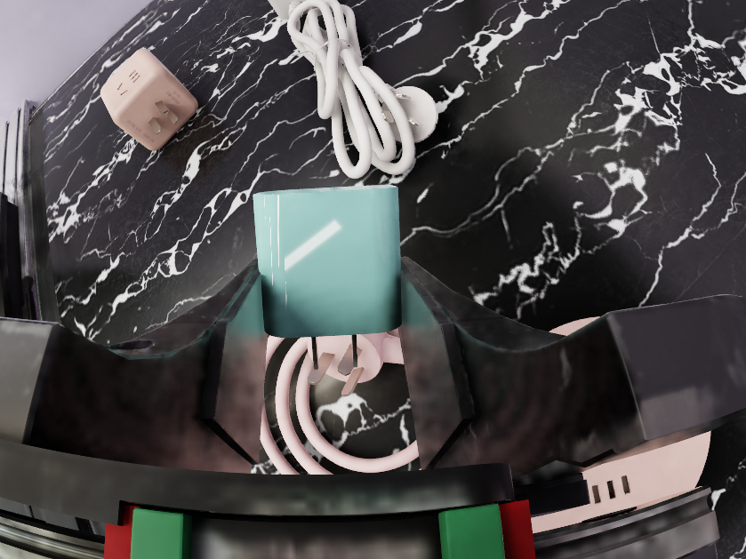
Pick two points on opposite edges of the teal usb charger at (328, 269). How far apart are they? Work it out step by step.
True size ≈ 4.2 cm
Endpoints: (325, 187), (332, 335)
Size in the image = √((332 - 325)² + (335 - 187)²) = 148 px
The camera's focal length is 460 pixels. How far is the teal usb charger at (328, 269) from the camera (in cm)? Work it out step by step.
Depth = focal length · true size / size in the image = 460 · 4.2 / 148 = 13.1 cm
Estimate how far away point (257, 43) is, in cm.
36.5
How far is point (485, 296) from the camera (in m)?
0.220
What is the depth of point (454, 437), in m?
0.087
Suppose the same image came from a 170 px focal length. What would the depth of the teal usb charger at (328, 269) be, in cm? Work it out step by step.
Depth = focal length · true size / size in the image = 170 · 4.2 / 148 = 4.8 cm
